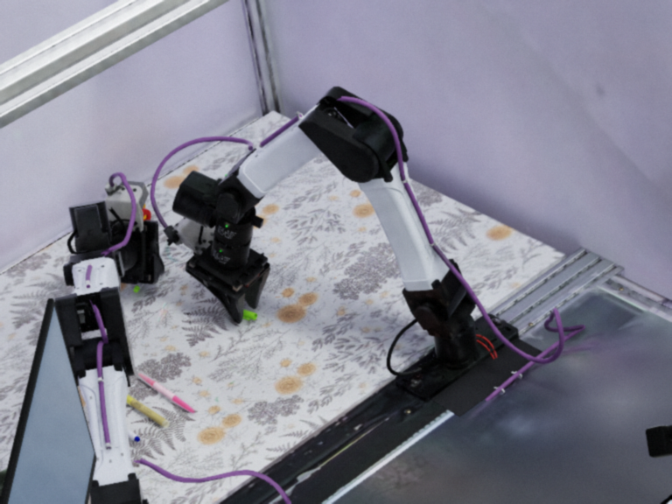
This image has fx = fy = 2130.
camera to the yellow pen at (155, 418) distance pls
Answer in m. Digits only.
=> 3.14
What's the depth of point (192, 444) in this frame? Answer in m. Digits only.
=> 3.10
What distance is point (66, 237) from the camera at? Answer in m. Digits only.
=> 3.56
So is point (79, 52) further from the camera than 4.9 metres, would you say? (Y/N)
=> N
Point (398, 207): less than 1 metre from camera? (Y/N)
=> N
